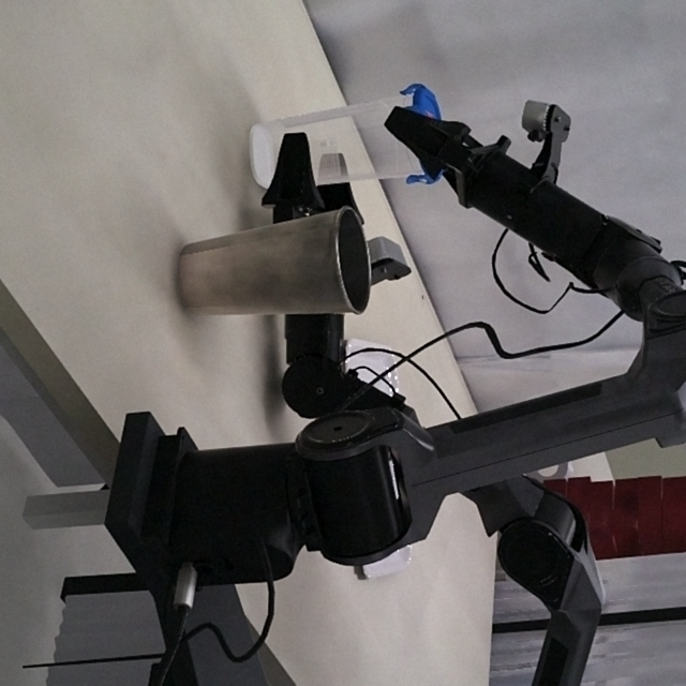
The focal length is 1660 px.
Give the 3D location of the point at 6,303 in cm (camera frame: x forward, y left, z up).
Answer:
(111.9, 22.7, 2.6)

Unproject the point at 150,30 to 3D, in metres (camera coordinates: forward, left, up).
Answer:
(1.378, 0.160, 0.259)

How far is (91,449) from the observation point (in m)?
1.319

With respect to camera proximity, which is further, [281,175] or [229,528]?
[281,175]

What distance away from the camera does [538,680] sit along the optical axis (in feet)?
5.115

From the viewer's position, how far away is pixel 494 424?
3.842 feet

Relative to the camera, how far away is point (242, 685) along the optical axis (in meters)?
1.316

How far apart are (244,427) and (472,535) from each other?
82.7 centimetres

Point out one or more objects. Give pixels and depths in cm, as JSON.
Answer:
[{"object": "silver metal cup", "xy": [300, 264], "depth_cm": 133.1}]

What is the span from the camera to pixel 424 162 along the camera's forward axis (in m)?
1.471

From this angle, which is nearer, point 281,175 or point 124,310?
point 124,310

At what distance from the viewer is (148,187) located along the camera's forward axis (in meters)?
1.342

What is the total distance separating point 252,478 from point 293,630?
43.7cm

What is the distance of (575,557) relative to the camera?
149.4 cm

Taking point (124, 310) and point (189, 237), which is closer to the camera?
point (124, 310)

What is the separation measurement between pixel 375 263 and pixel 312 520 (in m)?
0.404

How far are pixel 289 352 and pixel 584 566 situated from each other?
33.5 cm

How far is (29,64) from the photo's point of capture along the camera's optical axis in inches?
45.95
